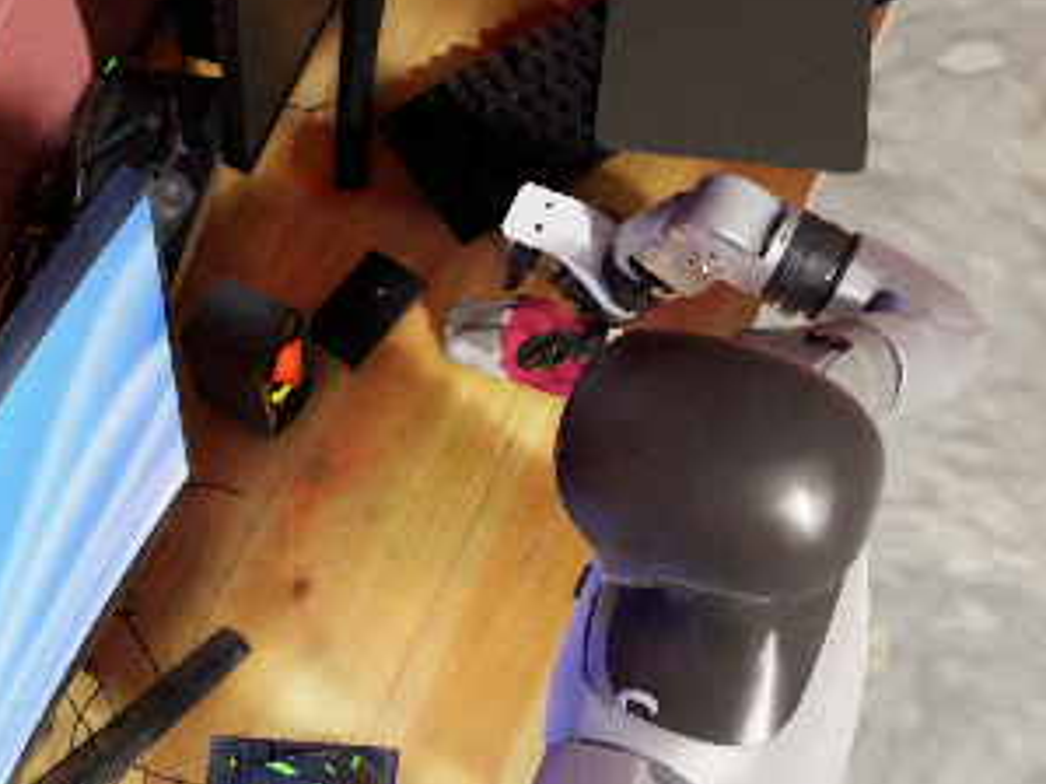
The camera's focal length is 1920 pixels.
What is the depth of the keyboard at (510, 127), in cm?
160.0
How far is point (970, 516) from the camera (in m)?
2.17
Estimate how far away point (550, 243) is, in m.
1.30
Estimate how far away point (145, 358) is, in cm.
113.2
